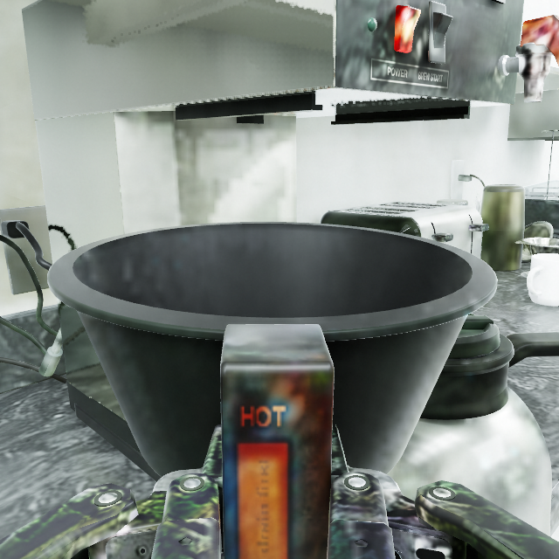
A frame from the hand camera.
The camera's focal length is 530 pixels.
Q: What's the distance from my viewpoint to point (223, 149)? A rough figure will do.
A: 0.48 m
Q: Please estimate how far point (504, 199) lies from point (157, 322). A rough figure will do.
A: 1.29 m
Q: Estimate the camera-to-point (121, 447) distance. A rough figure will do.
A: 0.55 m
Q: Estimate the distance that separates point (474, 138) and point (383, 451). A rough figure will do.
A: 1.53 m
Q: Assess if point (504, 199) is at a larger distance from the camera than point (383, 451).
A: yes
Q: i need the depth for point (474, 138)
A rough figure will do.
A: 1.54 m
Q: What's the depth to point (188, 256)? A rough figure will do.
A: 0.29 m
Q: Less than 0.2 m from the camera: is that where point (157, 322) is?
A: yes
